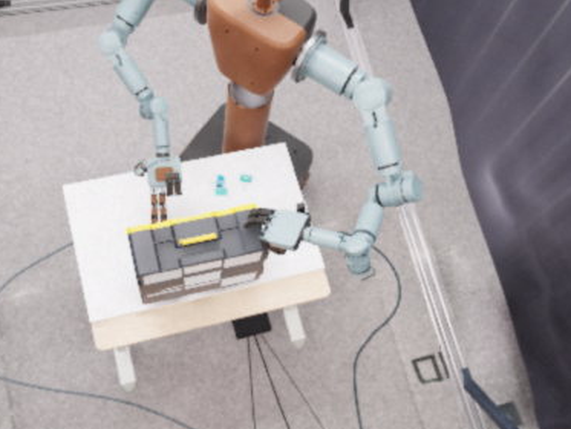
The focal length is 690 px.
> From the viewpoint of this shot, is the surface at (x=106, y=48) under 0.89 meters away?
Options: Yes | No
No
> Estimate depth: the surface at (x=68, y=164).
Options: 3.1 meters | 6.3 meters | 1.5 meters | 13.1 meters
3.1 meters
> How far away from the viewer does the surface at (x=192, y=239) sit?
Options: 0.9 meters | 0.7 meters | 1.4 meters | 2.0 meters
2.0 meters
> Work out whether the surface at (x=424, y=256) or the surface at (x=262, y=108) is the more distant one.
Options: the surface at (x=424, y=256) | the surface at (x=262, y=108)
the surface at (x=424, y=256)
